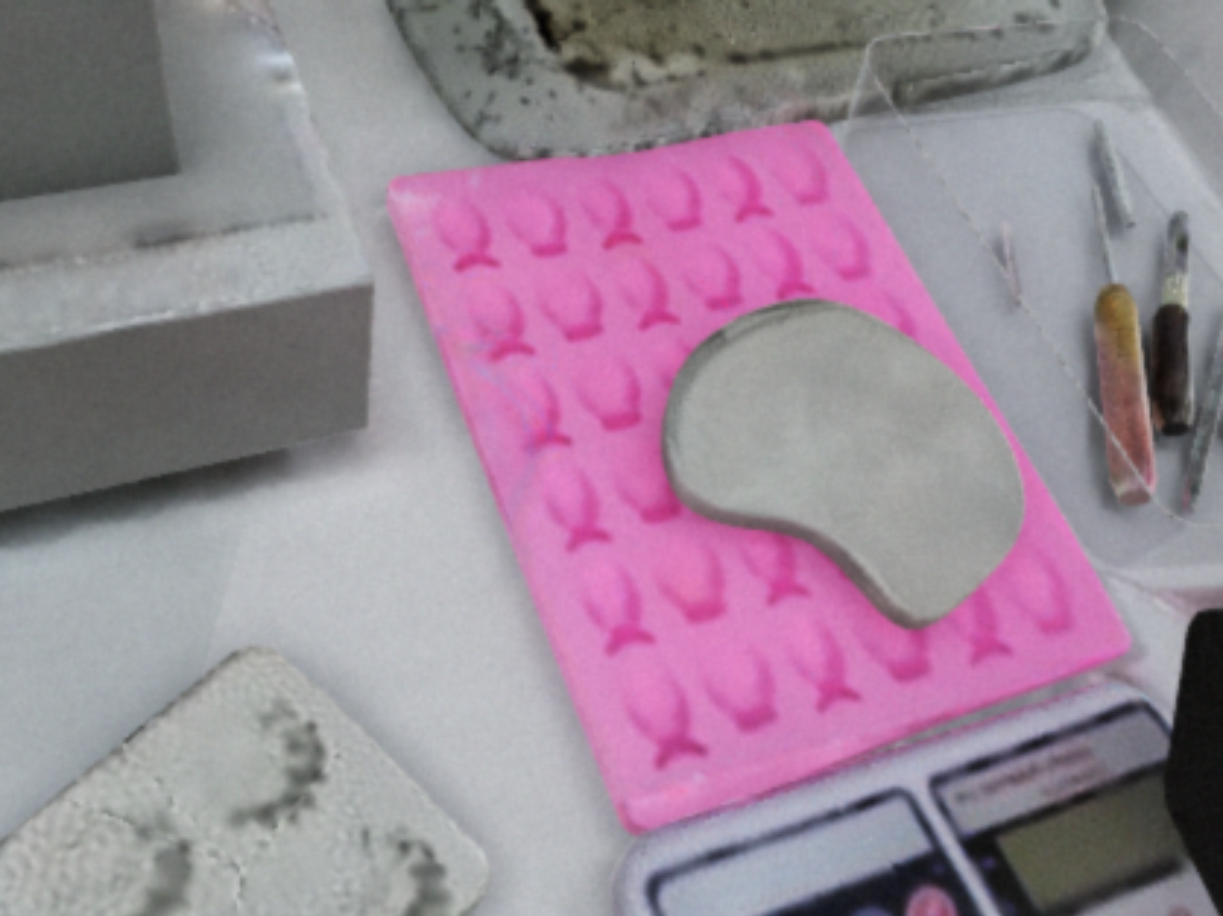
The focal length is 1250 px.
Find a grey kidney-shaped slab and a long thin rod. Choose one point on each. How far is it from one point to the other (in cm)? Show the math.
Grey kidney-shaped slab: at (937, 498), depth ≈ 31.8 cm
Long thin rod: at (1201, 446), depth ≈ 35.0 cm
Offset across the image ≈ 8.5 cm
Depth offset = 35.0 − 31.8 = 3.2 cm
Straight-line distance = √(offset across the image² + depth offset²) = √(8.5² + 3.2²) = 9.1 cm
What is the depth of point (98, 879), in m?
0.250
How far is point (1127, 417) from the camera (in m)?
0.342
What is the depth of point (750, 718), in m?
0.292
